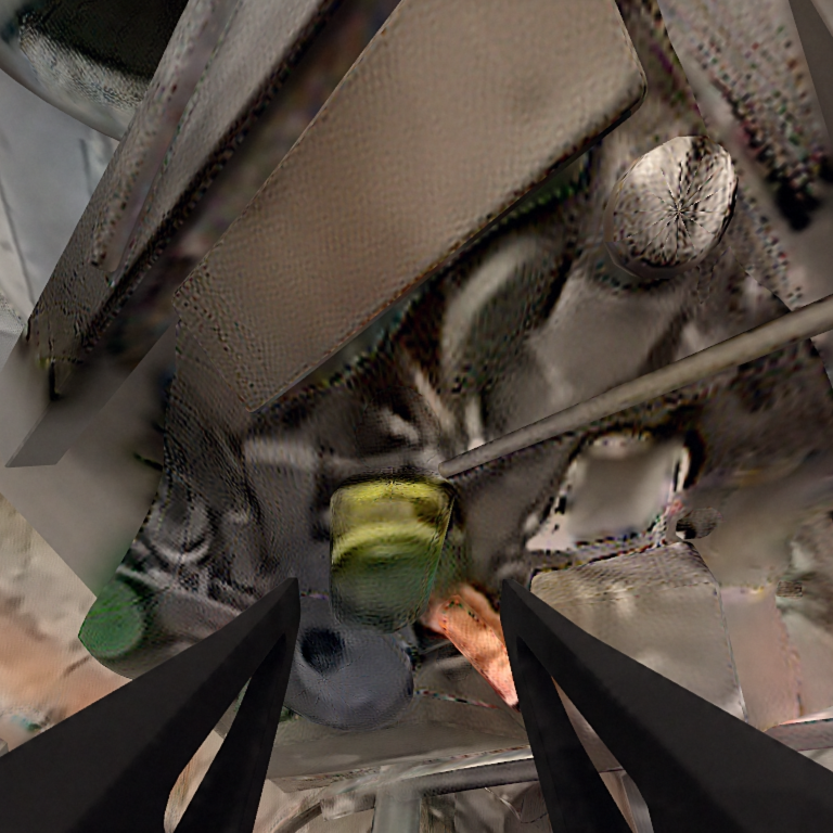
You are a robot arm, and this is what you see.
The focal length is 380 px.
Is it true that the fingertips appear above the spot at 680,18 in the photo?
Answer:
no
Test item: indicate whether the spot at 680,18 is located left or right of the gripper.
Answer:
right
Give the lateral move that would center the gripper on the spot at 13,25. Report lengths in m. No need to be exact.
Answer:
0.20 meters to the left
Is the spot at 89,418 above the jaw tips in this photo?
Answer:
yes
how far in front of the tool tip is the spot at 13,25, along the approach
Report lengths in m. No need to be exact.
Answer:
0.14 meters
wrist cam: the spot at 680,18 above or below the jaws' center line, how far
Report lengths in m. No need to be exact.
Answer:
0.14 meters up
